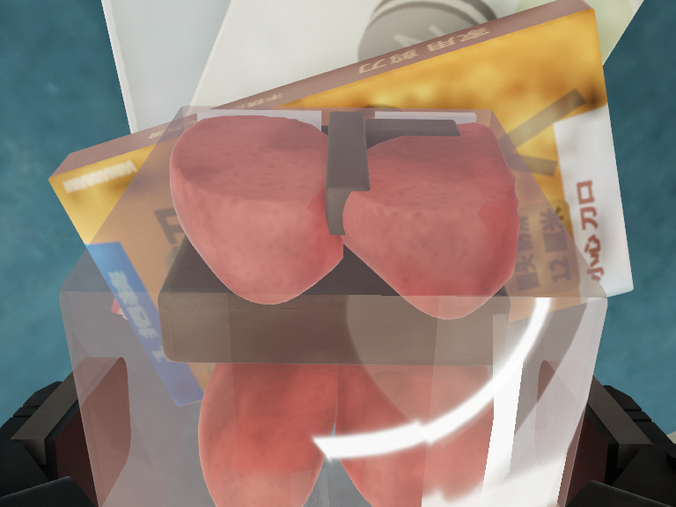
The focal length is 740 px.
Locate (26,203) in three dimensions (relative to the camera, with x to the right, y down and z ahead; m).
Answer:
(-0.134, -0.021, 0.318)

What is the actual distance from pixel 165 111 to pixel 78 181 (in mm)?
54

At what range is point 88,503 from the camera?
0.081m

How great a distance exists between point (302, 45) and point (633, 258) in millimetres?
198

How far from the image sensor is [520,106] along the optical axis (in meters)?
0.197

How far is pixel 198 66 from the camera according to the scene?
240mm

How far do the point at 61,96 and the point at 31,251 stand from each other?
0.245ft

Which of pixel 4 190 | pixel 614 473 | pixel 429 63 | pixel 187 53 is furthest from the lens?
pixel 4 190

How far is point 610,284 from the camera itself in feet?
0.733

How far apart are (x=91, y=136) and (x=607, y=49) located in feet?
0.664

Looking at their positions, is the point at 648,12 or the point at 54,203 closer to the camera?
the point at 648,12

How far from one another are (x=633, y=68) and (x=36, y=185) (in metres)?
0.250

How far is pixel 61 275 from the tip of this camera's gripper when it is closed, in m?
0.223

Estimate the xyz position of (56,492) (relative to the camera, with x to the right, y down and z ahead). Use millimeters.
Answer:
(-32, 27, 83)

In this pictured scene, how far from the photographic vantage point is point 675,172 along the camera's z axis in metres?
0.311

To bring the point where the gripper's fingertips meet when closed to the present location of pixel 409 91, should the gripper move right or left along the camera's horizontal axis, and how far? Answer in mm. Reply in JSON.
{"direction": "right", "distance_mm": 20}

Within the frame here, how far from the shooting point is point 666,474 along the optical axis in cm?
9.8

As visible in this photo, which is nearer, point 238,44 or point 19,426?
point 19,426

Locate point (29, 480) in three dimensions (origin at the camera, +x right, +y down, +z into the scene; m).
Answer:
(-0.040, 0.029, 0.095)

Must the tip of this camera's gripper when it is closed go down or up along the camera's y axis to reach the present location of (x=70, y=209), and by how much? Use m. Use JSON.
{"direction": "up", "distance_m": 0.041}

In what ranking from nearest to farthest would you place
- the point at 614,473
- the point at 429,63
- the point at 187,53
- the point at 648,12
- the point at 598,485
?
the point at 598,485 → the point at 614,473 → the point at 429,63 → the point at 187,53 → the point at 648,12

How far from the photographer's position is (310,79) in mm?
208

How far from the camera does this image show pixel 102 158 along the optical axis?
0.665ft

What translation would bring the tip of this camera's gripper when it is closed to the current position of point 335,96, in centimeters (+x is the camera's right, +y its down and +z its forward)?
(0.0, -7.0, 4.3)

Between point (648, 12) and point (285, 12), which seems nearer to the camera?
point (285, 12)

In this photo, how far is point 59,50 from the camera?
0.944 feet

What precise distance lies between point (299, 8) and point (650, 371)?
259mm
